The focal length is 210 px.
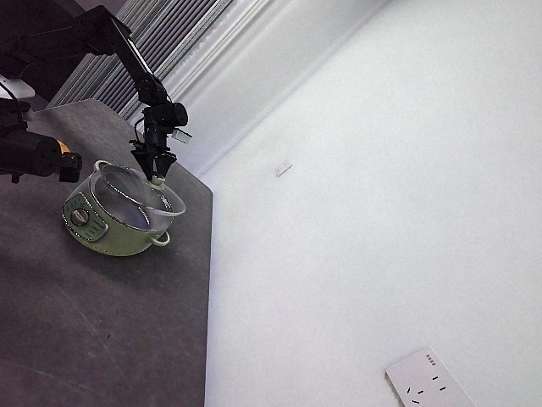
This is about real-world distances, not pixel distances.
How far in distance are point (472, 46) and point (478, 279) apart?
2.686 feet

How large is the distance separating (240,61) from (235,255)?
1442 millimetres

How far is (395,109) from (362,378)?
81.6 centimetres

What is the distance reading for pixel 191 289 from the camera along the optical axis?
0.74 metres

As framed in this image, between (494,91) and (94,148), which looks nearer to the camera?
(494,91)

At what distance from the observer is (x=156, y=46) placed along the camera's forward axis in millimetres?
1491

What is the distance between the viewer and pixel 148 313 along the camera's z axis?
0.56m

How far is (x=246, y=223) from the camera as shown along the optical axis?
0.93 metres

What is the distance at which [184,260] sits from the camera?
0.80 m

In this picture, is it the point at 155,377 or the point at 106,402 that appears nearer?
the point at 106,402

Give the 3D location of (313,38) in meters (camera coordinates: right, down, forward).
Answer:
(0.321, -1.236, 1.544)

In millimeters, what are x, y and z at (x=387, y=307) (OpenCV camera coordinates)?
(233, 208, 412)

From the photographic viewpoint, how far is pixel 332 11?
1.48 metres

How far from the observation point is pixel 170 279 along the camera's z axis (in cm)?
69.1

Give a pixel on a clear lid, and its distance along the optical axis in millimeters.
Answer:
(129, 191), 510 millimeters

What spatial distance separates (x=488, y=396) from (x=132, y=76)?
96.8 centimetres

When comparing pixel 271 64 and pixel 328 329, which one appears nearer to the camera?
pixel 328 329

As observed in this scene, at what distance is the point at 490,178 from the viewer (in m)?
0.43
